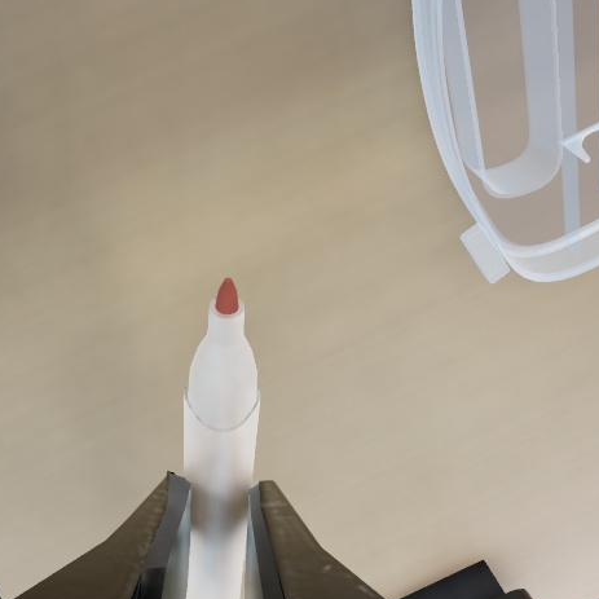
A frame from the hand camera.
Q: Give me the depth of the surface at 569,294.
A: 9.7in.
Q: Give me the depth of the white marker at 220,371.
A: 4.5in.
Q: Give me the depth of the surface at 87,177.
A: 6.3in.
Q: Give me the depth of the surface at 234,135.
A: 6.6in.
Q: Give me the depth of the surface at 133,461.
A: 8.7in.
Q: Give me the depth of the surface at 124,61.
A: 5.9in.
